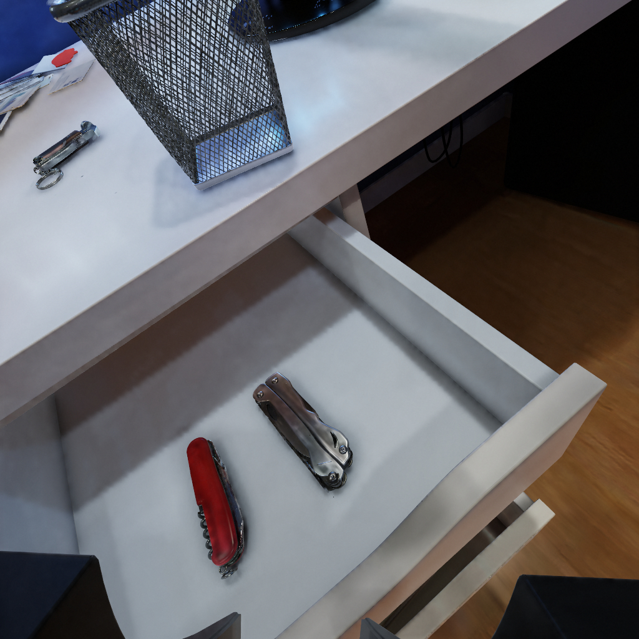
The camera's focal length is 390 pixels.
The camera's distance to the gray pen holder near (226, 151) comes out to 28.2cm.
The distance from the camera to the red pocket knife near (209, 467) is 28.0cm.
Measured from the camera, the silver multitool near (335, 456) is 25.8cm away.
